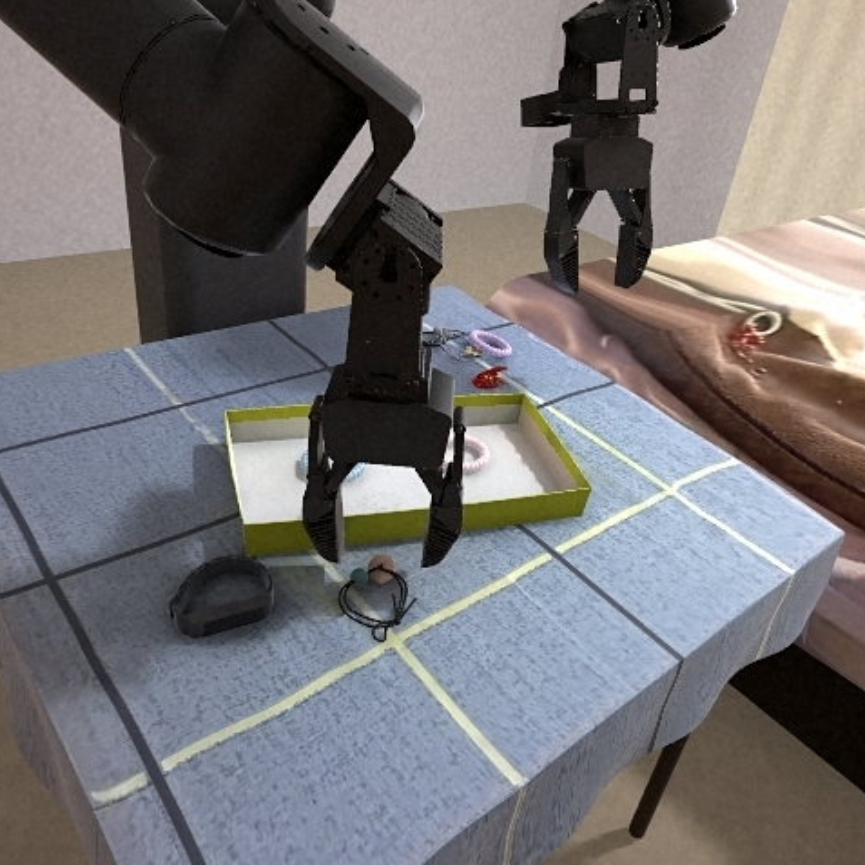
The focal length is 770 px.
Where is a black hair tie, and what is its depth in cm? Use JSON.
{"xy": [378, 568], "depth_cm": 56.7}
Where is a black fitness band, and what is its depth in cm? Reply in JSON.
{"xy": [214, 619], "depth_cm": 50.4}
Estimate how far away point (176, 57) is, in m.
0.37
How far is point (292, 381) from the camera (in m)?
0.80
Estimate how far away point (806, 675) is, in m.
1.12
